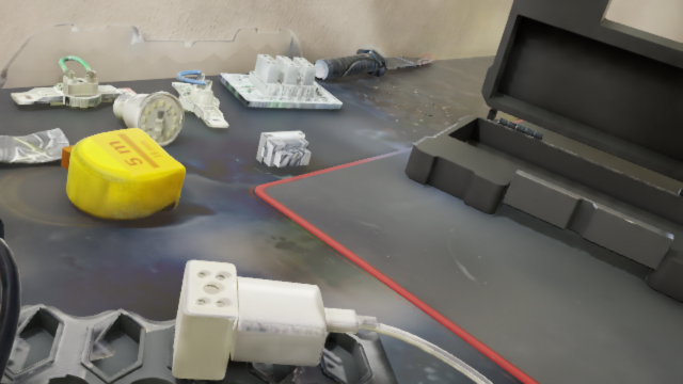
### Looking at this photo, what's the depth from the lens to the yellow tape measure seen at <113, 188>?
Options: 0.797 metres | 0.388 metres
0.388 metres

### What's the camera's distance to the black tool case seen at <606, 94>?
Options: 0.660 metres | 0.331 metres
0.660 metres

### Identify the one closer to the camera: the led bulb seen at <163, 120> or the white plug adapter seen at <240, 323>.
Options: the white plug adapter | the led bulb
the white plug adapter

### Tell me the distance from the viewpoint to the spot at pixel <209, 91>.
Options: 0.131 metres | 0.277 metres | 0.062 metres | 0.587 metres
0.587 metres

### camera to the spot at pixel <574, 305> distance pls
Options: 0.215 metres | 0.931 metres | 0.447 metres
0.447 metres

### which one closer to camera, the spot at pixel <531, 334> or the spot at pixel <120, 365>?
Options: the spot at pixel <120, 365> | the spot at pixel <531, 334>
the spot at pixel <120, 365>

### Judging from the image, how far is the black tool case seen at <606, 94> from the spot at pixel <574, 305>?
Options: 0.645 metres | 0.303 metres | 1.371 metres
0.303 metres

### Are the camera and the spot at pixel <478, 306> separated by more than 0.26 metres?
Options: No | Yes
Yes

